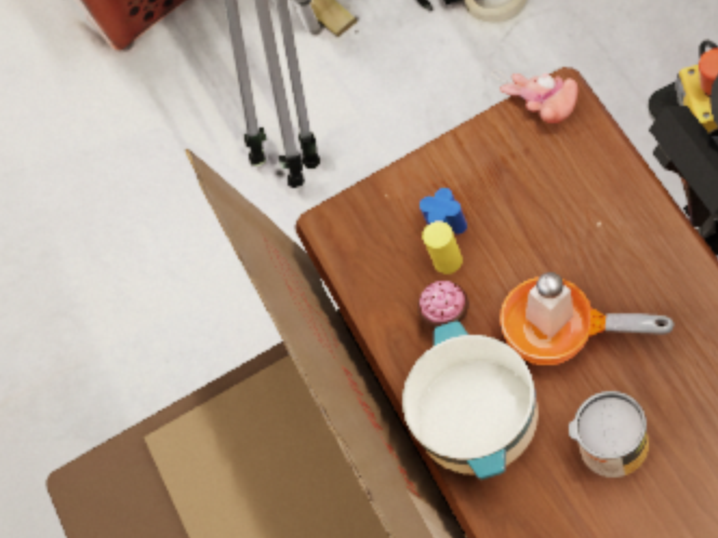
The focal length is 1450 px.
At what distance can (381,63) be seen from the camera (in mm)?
2557

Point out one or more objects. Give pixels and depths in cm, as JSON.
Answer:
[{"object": "pink cupcake", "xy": [446, 297], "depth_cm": 141.6}, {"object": "brown cardboard", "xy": [329, 526], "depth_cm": 151.8}, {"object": "orange toy frying pan", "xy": [535, 346], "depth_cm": 141.3}]

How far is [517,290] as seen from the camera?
1.42 metres

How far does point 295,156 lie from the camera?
2406 millimetres

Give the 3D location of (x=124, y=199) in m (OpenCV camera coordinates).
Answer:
(-0.411, -0.121, 2.556)

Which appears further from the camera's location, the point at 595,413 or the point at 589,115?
the point at 589,115

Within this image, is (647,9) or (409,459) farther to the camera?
(647,9)

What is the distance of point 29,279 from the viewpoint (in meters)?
2.53

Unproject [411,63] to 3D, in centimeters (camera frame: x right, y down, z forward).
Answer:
(9.3, -36.0, 254.2)

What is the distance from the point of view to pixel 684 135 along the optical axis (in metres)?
1.07

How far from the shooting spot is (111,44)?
269.4 cm

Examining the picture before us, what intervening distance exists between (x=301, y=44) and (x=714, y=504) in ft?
4.96

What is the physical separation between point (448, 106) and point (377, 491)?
1.33 meters

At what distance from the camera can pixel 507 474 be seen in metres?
1.37

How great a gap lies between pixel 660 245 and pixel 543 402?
0.664 ft

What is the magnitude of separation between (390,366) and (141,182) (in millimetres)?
1214

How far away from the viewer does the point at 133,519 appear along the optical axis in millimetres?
1580

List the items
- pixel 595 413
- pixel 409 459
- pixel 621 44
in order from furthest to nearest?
pixel 621 44 > pixel 409 459 > pixel 595 413
